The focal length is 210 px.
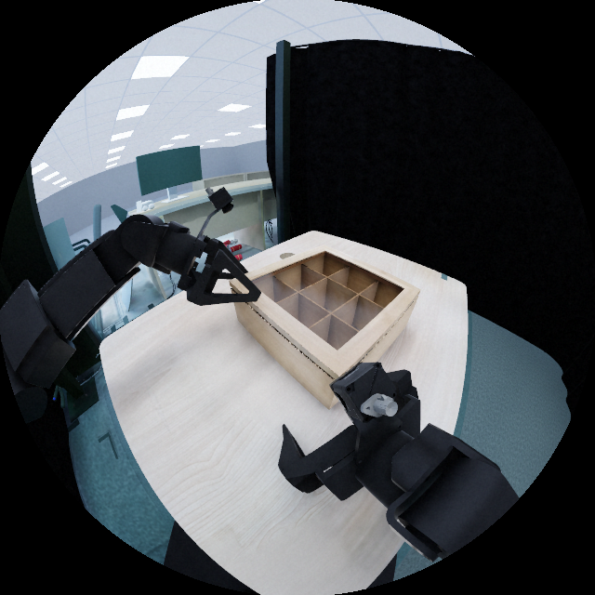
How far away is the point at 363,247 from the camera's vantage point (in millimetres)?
670

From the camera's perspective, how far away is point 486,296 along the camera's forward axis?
46.00 inches

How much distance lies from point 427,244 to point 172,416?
1772mm

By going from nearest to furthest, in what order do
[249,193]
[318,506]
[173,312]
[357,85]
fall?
1. [318,506]
2. [173,312]
3. [357,85]
4. [249,193]

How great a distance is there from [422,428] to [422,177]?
1.533m

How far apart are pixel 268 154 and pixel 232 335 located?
5.836 feet

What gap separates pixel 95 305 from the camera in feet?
0.561

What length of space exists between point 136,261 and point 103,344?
0.903 feet

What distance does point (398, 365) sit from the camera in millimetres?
294

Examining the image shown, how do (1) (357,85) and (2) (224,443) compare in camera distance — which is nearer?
(2) (224,443)

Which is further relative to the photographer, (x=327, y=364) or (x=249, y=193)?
(x=249, y=193)

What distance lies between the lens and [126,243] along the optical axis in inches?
7.36

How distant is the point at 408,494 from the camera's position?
7.1cm

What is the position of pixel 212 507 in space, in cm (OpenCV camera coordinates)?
(-9.4, 23.2, 12.9)

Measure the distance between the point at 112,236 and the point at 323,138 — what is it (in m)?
1.595

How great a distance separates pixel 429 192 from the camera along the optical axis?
1149 millimetres

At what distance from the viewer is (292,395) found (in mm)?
260

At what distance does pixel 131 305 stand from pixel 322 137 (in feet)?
6.797

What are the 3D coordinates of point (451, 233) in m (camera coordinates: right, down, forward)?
(1.137, -0.471, 1.180)

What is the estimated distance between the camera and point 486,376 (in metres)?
0.835

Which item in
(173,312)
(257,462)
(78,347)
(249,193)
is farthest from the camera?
(249,193)

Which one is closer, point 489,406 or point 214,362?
point 214,362

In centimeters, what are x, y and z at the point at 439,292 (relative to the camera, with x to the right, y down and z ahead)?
(37.9, -1.4, 46.2)
